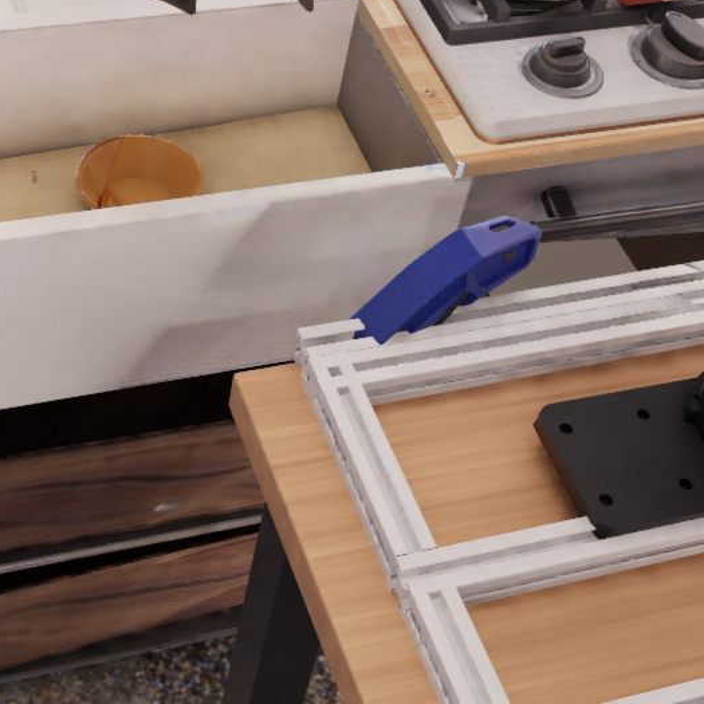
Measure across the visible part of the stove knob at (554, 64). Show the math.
True size ≈ 3.4 cm
Opposite edges: (529, 68), (588, 60)
Size in pixels = √((588 - 529)² + (68 - 60)²) = 60 px
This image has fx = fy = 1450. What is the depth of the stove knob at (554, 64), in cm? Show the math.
Distance = focal length × true size / size in pixels = 1450 × 3.4 / 60 = 82.2 cm
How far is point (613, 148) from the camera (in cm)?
84.5
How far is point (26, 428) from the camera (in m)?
1.09
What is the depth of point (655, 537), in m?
0.63
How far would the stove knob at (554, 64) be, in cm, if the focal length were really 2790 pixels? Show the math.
Distance = focal length × true size / size in pixels = 2790 × 3.4 / 60 = 158.1 cm
